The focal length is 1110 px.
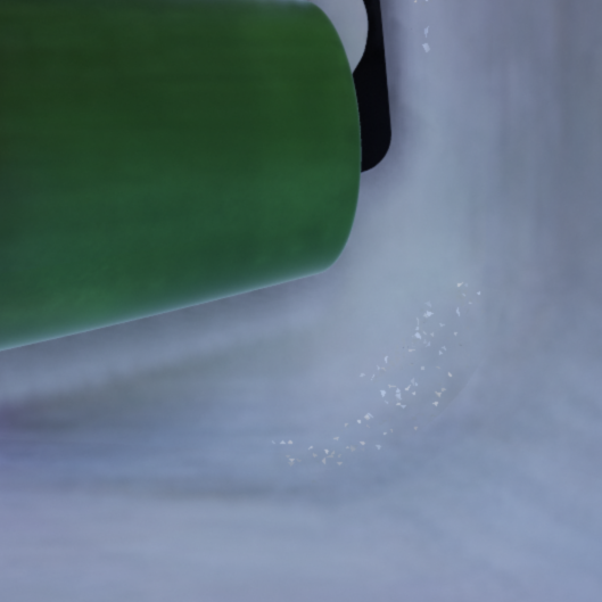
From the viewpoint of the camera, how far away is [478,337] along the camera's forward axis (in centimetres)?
25.8

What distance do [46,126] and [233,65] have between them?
0.122ft

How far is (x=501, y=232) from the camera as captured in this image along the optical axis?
10.30 inches

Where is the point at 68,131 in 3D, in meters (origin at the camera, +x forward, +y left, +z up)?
(0.183, 0.039, 0.028)

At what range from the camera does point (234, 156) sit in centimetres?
19.6

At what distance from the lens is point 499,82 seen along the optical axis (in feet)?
0.877

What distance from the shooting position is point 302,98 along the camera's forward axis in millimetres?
202

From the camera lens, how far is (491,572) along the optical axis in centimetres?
17.8

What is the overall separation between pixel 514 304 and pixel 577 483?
0.213 feet

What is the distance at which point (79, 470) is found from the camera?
23.1 centimetres

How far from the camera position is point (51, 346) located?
24.7 cm

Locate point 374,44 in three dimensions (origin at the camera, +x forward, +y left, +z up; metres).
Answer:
(0.262, -0.017, 0.060)

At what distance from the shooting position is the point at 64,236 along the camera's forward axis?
0.612ft

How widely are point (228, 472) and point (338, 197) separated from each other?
0.224ft

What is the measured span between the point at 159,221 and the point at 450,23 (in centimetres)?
11.4

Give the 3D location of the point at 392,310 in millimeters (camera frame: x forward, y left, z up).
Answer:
(263, -21, -2)

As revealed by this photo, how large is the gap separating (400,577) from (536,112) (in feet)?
0.415
